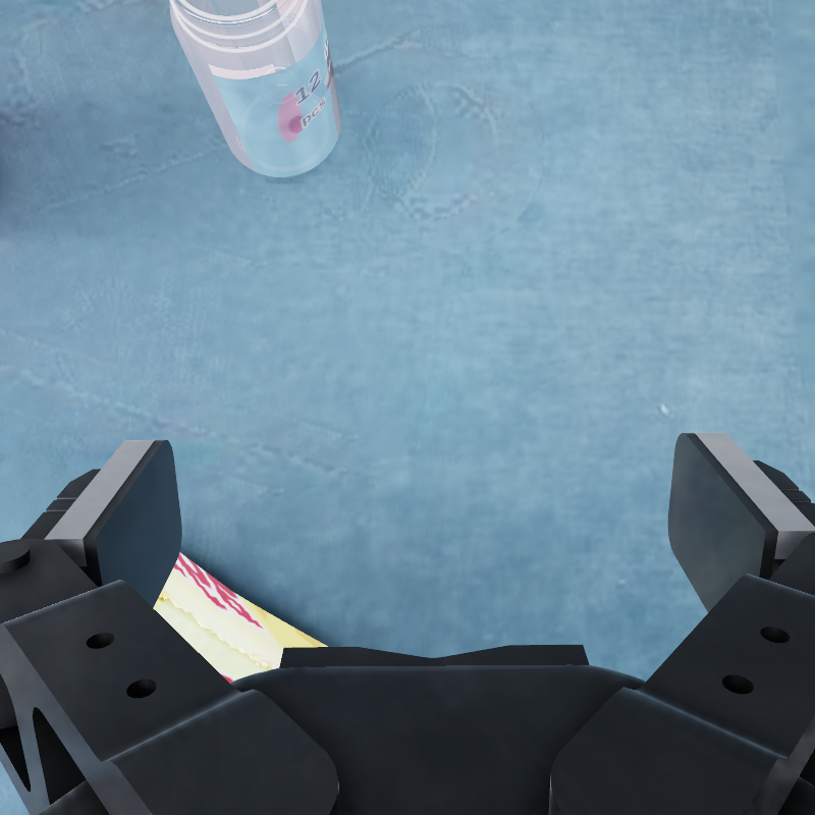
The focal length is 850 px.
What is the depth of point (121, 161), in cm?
40.1
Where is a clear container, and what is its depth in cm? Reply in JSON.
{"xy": [253, 63], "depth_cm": 30.0}
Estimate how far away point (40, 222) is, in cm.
39.7
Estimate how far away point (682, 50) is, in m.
0.403
